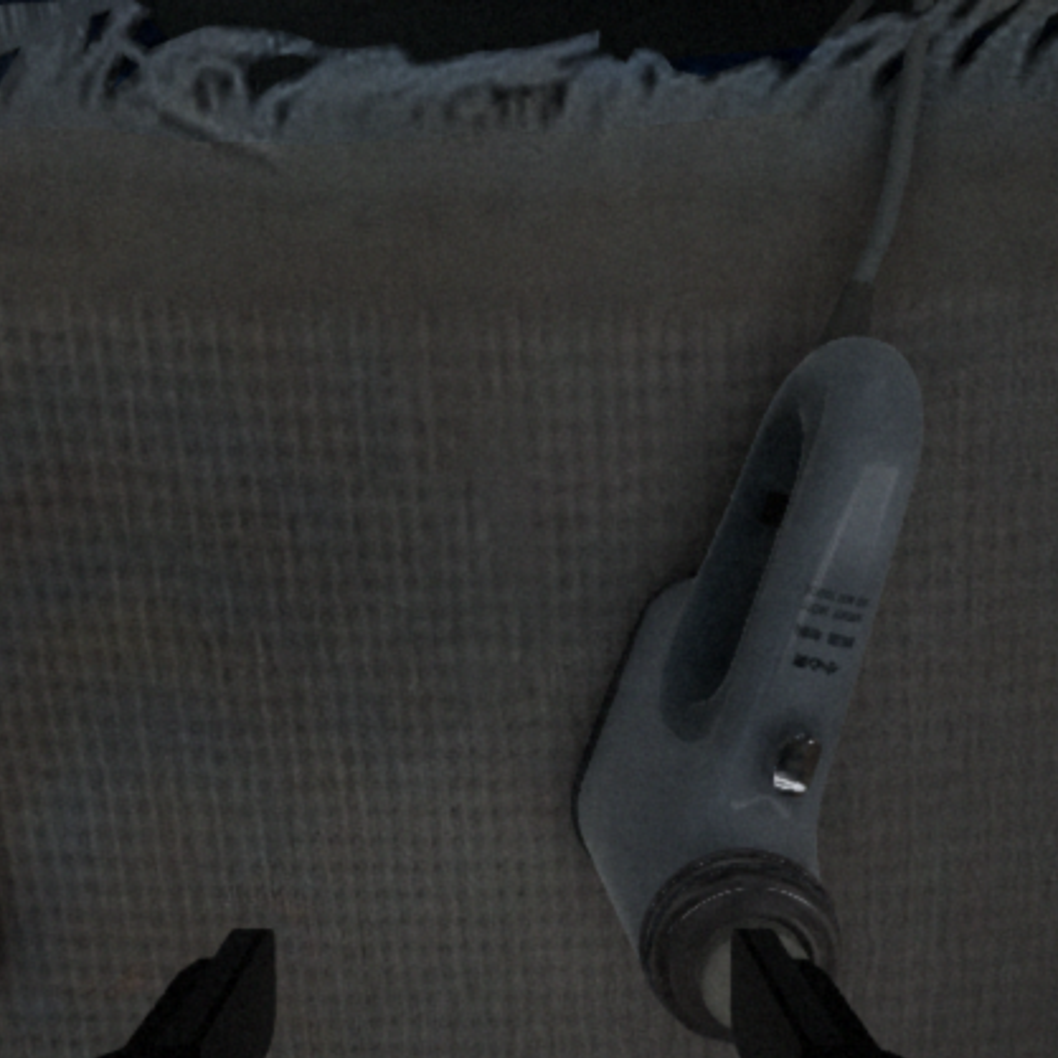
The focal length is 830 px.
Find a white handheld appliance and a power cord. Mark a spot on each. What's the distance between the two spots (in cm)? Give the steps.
White handheld appliance: at (709, 767), depth ≈ 24.1 cm
Power cord: at (901, 130), depth ≈ 26.5 cm
Offset in the image plane ≈ 20.8 cm
Depth offset = 26.5 - 24.1 = 2.4 cm
Distance = √(offset in the image plane² + depth offset²) = √(20.8² + 2.4²) = 20.9 cm
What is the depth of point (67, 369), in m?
0.292
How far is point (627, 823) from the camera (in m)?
0.267
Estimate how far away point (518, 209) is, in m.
0.286
